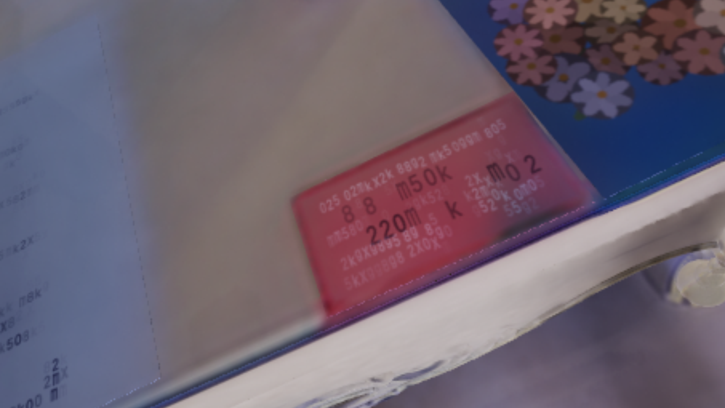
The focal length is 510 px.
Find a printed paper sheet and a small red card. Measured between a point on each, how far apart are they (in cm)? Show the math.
Printed paper sheet: pixel (28, 277), depth ≈ 20.2 cm
Small red card: pixel (463, 210), depth ≈ 17.2 cm
Gap across the image ≈ 16.9 cm
Depth gap = 20.2 − 17.2 = 3.0 cm
Straight-line distance = √(gap across the image² + depth gap²) = √(16.9² + 3.0²) = 17.2 cm
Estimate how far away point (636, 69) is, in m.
0.181
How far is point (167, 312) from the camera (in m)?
0.181
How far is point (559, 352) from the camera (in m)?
0.579
